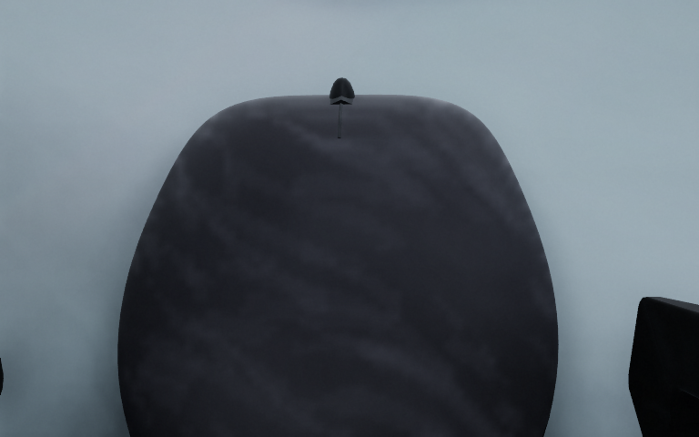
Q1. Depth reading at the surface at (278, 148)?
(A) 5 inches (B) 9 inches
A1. A

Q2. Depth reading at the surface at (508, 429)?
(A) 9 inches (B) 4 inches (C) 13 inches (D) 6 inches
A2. B

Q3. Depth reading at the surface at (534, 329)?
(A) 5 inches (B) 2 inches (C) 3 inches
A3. A

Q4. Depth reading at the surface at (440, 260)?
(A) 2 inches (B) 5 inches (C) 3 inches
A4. B

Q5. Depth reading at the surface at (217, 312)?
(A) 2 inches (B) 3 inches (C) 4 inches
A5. C

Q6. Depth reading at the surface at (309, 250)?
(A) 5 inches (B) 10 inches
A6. A

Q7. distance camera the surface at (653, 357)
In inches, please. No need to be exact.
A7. 4 inches.

